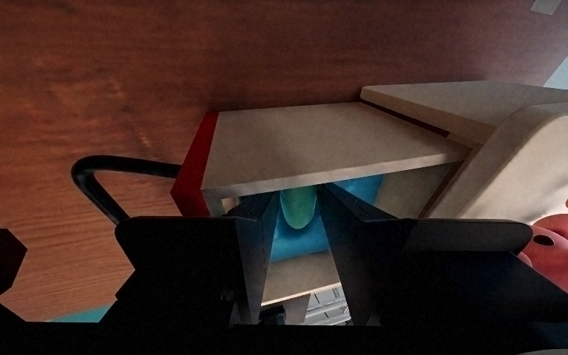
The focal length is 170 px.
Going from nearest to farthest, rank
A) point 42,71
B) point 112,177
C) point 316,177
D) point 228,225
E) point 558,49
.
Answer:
point 228,225 → point 316,177 → point 42,71 → point 112,177 → point 558,49

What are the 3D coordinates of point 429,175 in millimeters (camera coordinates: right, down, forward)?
(75, -1, 87)

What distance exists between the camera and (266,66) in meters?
0.11

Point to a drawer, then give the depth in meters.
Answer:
(282,154), 0.071 meters

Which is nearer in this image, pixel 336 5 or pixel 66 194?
pixel 336 5

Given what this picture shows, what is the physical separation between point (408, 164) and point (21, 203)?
252 mm

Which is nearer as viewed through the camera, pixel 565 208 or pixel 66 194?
pixel 565 208

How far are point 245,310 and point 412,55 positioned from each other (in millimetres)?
188

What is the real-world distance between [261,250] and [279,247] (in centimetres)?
7.3

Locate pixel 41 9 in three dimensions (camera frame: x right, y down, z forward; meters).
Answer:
(-0.111, -0.077, 0.077)

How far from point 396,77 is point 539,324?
0.16m

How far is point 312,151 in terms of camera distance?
7.3 cm

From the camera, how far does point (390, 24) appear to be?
0.368 ft

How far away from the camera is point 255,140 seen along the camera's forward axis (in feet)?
0.27

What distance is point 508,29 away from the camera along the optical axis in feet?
0.43

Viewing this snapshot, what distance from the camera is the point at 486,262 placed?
38mm

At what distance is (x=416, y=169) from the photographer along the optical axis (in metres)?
0.09

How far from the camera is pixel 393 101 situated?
102mm
